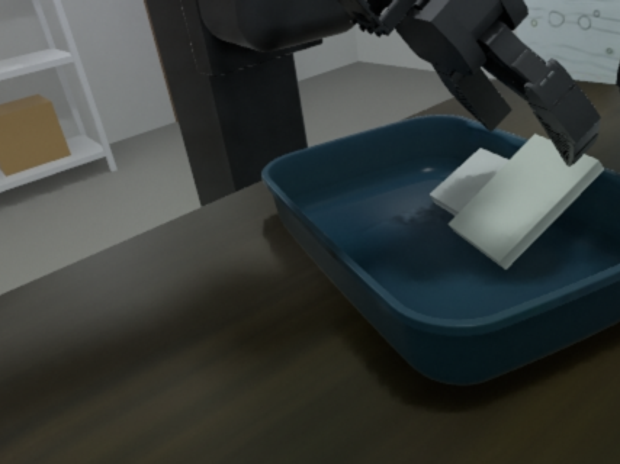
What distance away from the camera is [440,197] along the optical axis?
0.583 metres

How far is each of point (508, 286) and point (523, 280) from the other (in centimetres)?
1.5

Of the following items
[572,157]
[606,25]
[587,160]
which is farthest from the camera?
[606,25]

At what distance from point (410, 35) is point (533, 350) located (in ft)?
0.787

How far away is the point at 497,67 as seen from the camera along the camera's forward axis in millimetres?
399

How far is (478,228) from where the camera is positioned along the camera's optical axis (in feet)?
1.666

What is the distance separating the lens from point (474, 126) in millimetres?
615

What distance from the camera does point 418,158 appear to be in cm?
67.2

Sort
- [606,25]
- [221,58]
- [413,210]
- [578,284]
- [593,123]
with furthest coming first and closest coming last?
1. [606,25]
2. [221,58]
3. [413,210]
4. [593,123]
5. [578,284]

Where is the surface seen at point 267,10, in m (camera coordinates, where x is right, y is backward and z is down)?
(-0.047, -0.628, -0.246)

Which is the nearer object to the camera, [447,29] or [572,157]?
[447,29]

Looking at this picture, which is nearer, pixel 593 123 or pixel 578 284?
pixel 578 284

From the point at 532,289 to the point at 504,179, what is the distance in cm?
11.5

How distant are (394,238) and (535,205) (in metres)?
0.134

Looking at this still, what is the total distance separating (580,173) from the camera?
46.8cm

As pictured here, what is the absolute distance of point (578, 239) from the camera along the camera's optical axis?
0.501 metres

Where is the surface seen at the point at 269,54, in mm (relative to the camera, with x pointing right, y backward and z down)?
(-57, -787, -248)

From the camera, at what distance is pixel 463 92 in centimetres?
49.2

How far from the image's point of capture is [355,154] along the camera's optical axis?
0.642 meters

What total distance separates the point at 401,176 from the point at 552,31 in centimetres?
46.9

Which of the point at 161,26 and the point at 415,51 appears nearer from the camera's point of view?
the point at 415,51

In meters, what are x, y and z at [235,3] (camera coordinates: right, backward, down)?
(-0.083, -0.635, -0.257)

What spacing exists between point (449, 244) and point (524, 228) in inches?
3.01
